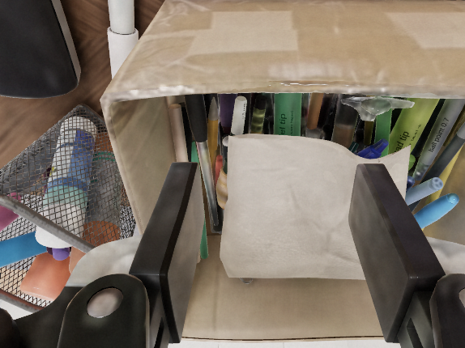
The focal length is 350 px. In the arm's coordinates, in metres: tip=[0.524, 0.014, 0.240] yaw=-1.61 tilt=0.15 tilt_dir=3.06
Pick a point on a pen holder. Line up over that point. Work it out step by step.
Pen holder: pixel (34, 214)
Spot straight below the gripper: (268, 15)
Error right in the picture ~ -0.117 m
Error up in the picture ~ -0.064 m
Picture right, in the arm's axes = (cos(yaw), sin(yaw)) = (cos(-1.61), sin(-1.61)) = (-0.039, -0.999)
Picture up, in the arm's axes = (-sin(yaw), cos(yaw)) = (0.999, -0.039)
Move = error right * picture right + error up * picture up = -0.117 * (-0.039, -0.999) + (-0.064) * (0.999, -0.039) = (-0.059, 0.119) m
New position = tip + move = (0.524, 0.014) + (-0.059, 0.119) = (0.465, 0.133) m
Length of the move = sqrt((-0.059)**2 + 0.119**2) = 0.133 m
Already lined up (within 0.02 m)? 0.133 >= 0.02, so no
